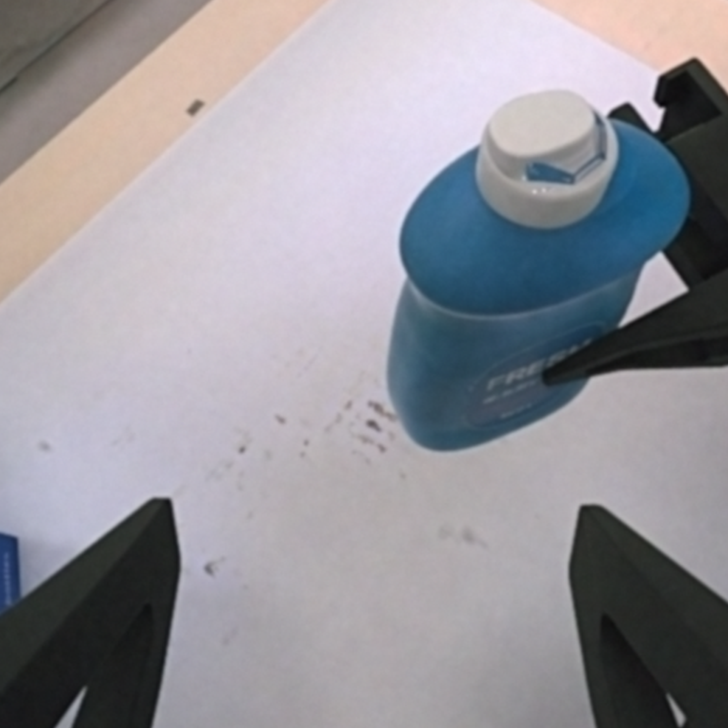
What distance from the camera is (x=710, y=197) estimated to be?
25.4cm

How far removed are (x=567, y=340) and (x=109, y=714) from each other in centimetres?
20.1

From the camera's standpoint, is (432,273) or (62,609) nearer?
(62,609)

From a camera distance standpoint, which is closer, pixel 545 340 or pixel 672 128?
pixel 545 340

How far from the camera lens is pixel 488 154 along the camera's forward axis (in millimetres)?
184

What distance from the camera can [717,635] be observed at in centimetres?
7.3

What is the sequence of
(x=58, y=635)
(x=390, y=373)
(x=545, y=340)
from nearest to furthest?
1. (x=58, y=635)
2. (x=545, y=340)
3. (x=390, y=373)

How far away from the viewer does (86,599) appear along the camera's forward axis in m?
0.077

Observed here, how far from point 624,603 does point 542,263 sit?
121mm

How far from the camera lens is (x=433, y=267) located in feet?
0.672

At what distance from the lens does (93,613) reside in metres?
0.079

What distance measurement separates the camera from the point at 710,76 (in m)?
0.266

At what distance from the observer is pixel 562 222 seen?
7.47 inches

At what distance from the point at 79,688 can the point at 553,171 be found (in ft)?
0.486

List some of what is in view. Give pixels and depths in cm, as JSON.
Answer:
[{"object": "blue plastic bottle", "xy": [570, 289], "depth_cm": 20.6}]

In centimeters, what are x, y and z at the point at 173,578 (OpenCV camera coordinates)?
(-2.8, 3.1, 11.0)

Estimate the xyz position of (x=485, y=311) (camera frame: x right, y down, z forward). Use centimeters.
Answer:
(3.4, -1.5, 20.8)
